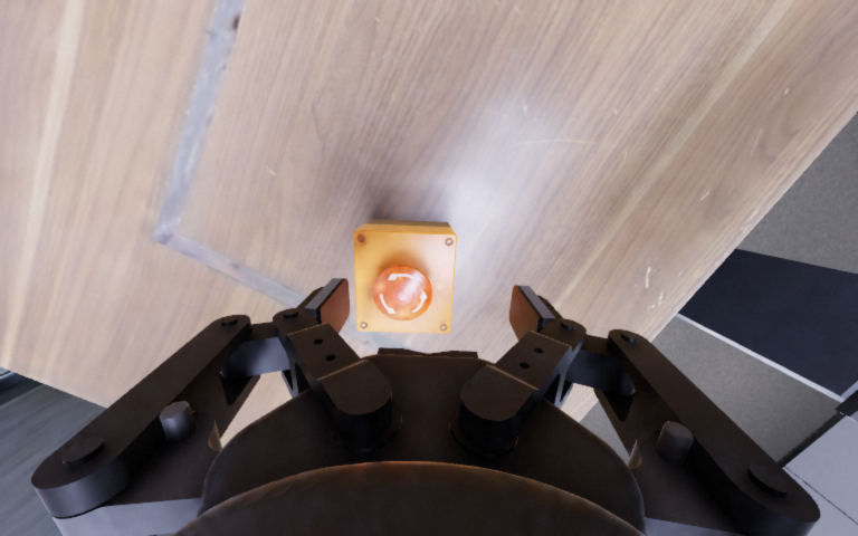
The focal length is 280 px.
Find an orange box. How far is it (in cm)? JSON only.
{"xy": [401, 295], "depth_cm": 18.2}
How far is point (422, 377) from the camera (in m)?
0.075
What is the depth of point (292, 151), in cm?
23.3
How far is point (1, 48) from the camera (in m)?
0.210
